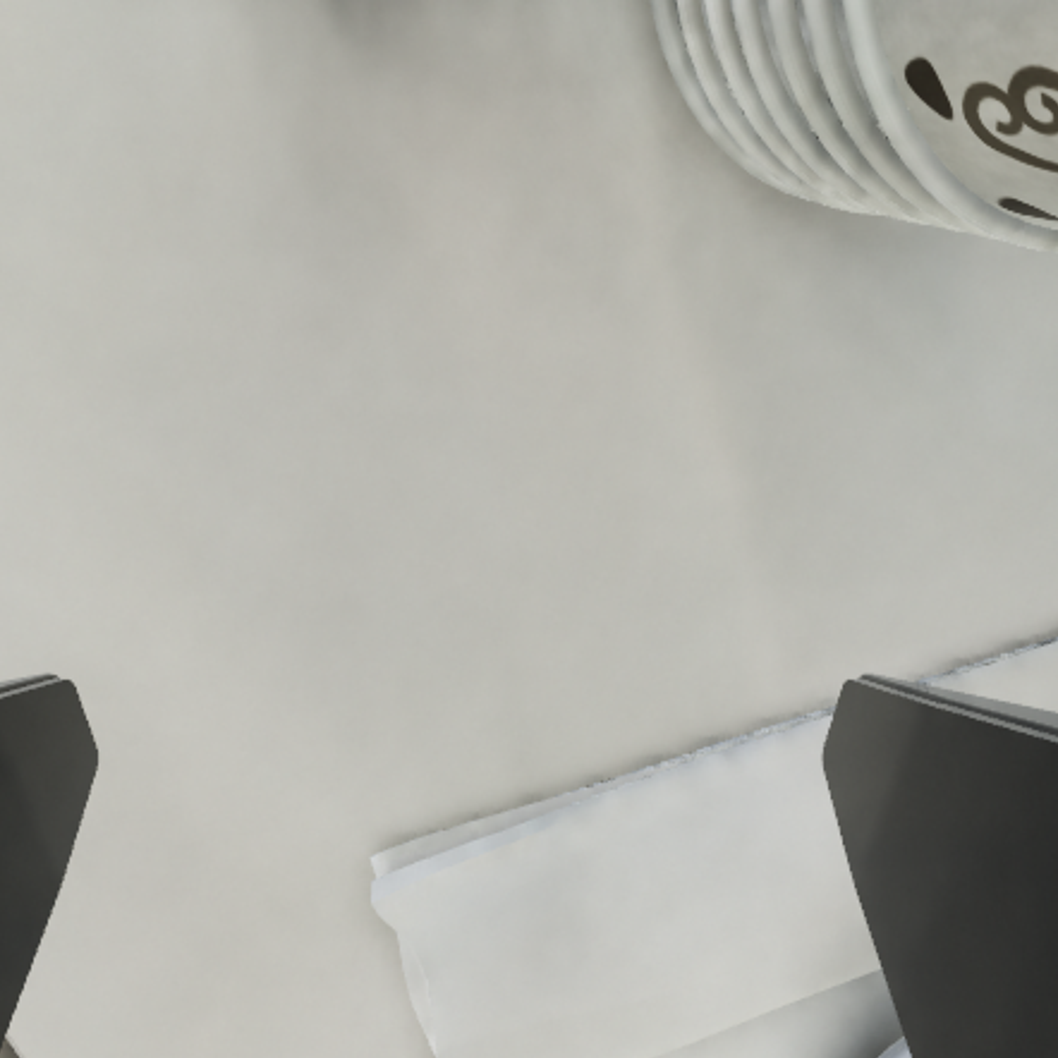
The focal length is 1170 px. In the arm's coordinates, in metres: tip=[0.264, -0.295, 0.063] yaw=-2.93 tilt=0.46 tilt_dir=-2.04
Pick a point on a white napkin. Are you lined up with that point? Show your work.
White napkin: pixel (506, 968)
Going straight down, the gripper lands at: (291, 424)
Error right in the picture ≈ 0.037 m
Error up in the picture ≈ -0.122 m
Picture right, in the arm's axes = (cos(yaw), sin(yaw)) = (cos(-2.93), sin(-2.93)) = (-0.978, -0.210)
Picture up, in the arm's axes = (-sin(yaw), cos(yaw)) = (0.210, -0.978)
Move = error right × picture right + error up × picture up = 0.037 × (-0.978, -0.210) + (-0.122) × (0.210, -0.978) = (-0.062, 0.112) m
New position = tip + move = (0.264, -0.295) + (-0.062, 0.112) = (0.202, -0.183) m
Length of the move = √((-0.062)² + 0.112²) = 0.128 m
Lined up (within 0.02 m)? 0.128 ≥ 0.02, so no
